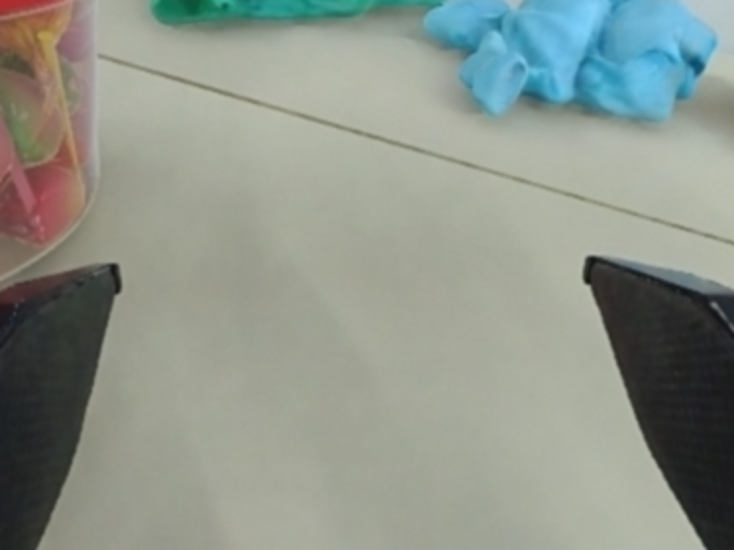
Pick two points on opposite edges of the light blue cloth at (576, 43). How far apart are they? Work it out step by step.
True size ≈ 19.3 cm
Edge pixels: (435, 38), (715, 48)
Apparent size = √((715 − 435)² + (48 − 38)²) = 280 px
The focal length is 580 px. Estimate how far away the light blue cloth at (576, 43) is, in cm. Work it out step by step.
Depth = focal length × true size / apparent size = 580 × 19.3 / 280 = 40.0 cm
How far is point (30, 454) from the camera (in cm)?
7.1
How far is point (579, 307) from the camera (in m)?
0.212
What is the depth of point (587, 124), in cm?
36.9
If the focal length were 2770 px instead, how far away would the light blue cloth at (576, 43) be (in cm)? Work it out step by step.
Depth = focal length × true size / apparent size = 2770 × 19.3 / 280 = 190.9 cm
